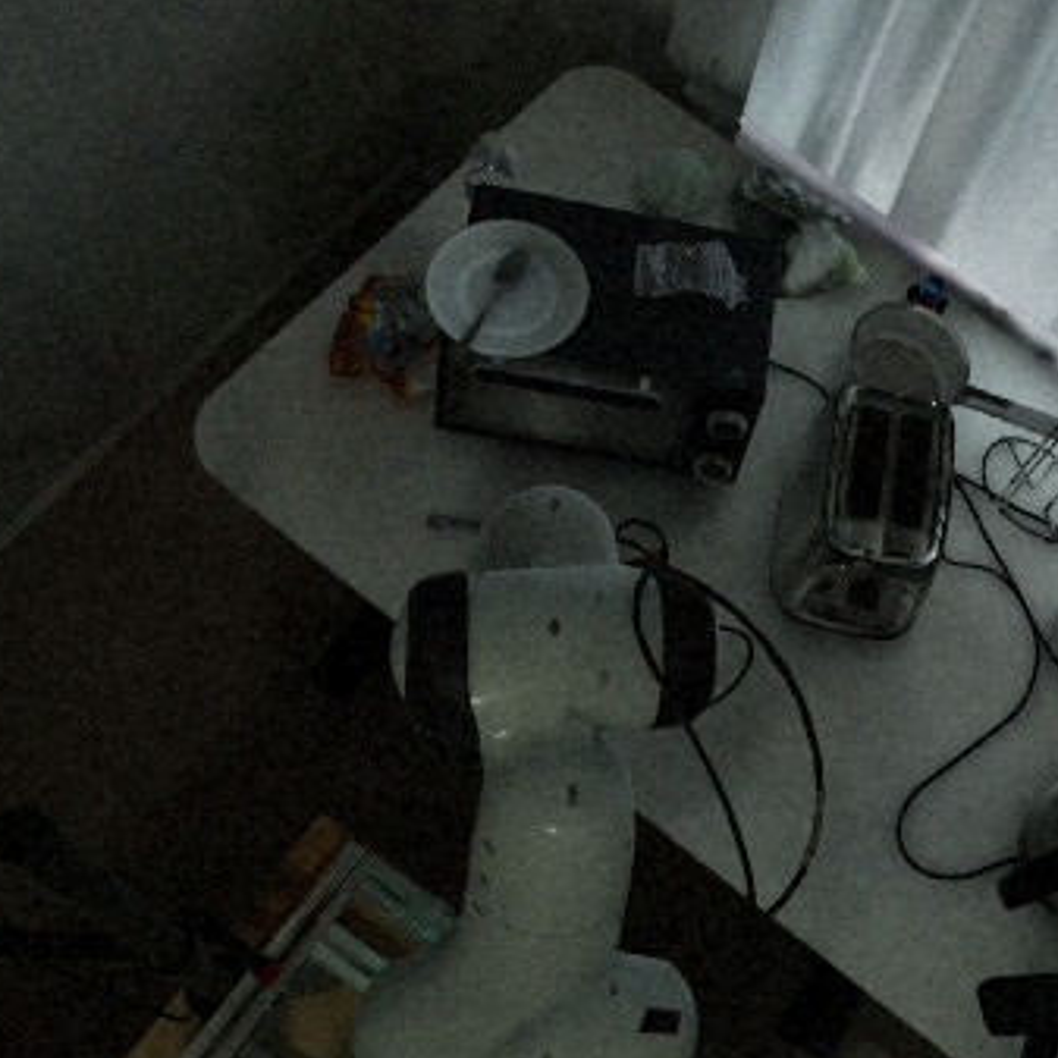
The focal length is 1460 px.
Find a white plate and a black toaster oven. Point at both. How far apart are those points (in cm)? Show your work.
White plate: pixel (557, 315), depth ≈ 158.1 cm
Black toaster oven: pixel (569, 397), depth ≈ 156.4 cm
Difference across the image ≈ 9.0 cm
Depth difference = 158.1 − 156.4 = 1.7 cm
Straight-line distance = √(difference across the image² + depth difference²) = √(9.0² + 1.7²) = 9.2 cm
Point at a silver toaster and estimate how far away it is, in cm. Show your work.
Pixel: (880, 510)
Edge pixels: (834, 633), (895, 389)
Size in the image = √((895 − 834)² + (633 − 389)²) = 252 px
Physical size ≈ 28.7 cm
Distance = focal length × physical size ÷ size in the image = 1460 × 28.7 ÷ 252 = 166.3 cm
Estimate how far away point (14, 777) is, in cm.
219.2
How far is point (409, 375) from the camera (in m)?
1.714
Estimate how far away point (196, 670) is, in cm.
230.3
